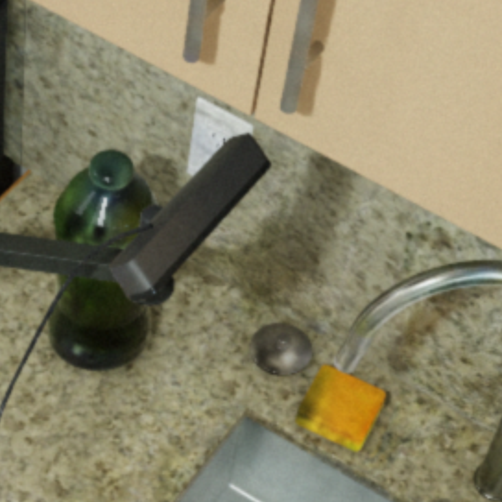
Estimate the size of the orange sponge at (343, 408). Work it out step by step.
Physical size ≈ 7.8 cm
Edge pixels: (306, 391), (374, 423)
Size in pixels = √((374 - 306)² + (423 - 391)²) = 75 px
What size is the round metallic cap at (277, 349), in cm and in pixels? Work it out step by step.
Physical size ≈ 6.9 cm
Edge pixels: (249, 349), (311, 349)
Size in pixels = 311 - 249 = 62 px
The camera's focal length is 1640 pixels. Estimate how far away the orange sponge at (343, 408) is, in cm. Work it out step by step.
Depth = focal length × physical size / size in pixels = 1640 × 7.8 / 75 = 170.6 cm
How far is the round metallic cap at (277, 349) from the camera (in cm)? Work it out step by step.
Depth = focal length × physical size / size in pixels = 1640 × 6.9 / 62 = 182.5 cm
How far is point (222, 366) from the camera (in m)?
1.785
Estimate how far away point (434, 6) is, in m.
1.043
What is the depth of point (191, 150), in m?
1.744
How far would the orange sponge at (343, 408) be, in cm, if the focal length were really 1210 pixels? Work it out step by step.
Depth = focal length × physical size / size in pixels = 1210 × 7.8 / 75 = 125.8 cm
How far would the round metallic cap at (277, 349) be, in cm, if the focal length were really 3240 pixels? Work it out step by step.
Depth = focal length × physical size / size in pixels = 3240 × 6.9 / 62 = 360.6 cm
